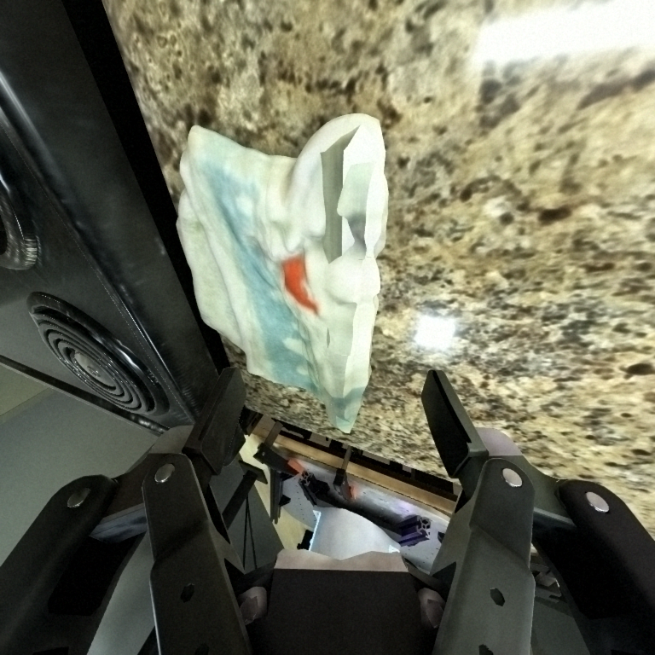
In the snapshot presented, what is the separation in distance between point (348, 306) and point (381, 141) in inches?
2.50

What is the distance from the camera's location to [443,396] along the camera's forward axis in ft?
0.289

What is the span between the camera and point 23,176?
13.5cm

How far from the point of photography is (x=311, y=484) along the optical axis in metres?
0.479

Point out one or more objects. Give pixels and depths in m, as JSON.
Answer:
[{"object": "stove coil", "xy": [84, 360], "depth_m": 0.253}]

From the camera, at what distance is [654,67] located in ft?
0.237

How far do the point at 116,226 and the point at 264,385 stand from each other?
0.188m

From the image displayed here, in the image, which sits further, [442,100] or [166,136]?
[166,136]

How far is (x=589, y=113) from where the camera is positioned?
8.1 cm

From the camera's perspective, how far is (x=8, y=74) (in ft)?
0.319

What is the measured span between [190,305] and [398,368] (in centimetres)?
19.2

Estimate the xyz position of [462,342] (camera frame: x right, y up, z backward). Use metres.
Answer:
(0.089, -0.010, -0.146)

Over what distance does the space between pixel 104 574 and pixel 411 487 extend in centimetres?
47.0

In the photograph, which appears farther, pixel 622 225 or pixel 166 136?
pixel 166 136

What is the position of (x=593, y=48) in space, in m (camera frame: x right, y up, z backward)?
(0.088, 0.093, -0.074)

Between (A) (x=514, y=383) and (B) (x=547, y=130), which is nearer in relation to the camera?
(B) (x=547, y=130)

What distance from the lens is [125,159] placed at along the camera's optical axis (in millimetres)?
140

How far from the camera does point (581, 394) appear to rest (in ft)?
0.453
